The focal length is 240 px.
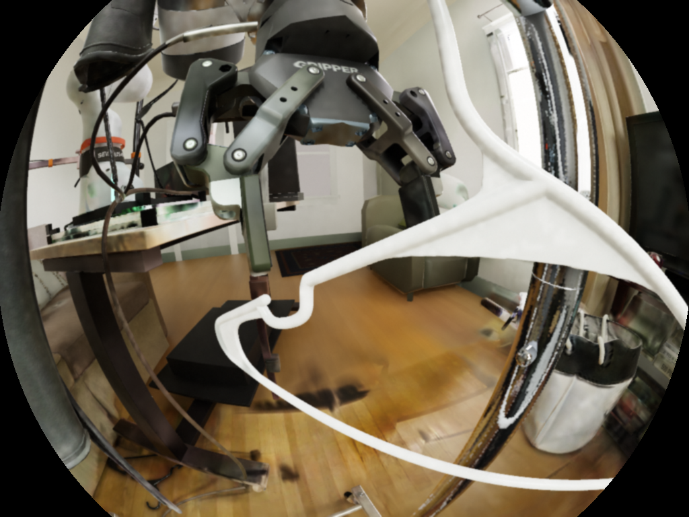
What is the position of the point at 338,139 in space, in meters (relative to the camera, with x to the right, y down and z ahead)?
(-0.003, -0.060, 0.112)

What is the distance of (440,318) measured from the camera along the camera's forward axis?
1.432 m

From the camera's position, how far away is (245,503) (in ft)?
1.259

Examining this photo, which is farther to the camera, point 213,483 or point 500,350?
point 500,350

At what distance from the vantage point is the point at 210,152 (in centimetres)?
7.5

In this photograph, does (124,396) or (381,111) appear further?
(124,396)

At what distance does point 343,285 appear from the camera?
2.061 m

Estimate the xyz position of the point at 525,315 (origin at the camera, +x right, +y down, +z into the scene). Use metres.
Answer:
(0.074, 0.023, 0.077)

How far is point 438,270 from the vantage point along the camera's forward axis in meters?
1.631

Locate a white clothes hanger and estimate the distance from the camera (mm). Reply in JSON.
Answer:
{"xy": [533, 231], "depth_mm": 49}

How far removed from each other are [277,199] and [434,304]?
1276 mm

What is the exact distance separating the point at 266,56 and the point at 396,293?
1.863m

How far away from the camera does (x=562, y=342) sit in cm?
6.3

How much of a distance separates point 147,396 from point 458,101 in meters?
0.732

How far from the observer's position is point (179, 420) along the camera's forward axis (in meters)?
0.640

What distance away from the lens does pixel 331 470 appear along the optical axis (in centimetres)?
53.8

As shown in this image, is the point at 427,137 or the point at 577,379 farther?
the point at 577,379

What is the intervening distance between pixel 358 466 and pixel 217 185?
0.831m
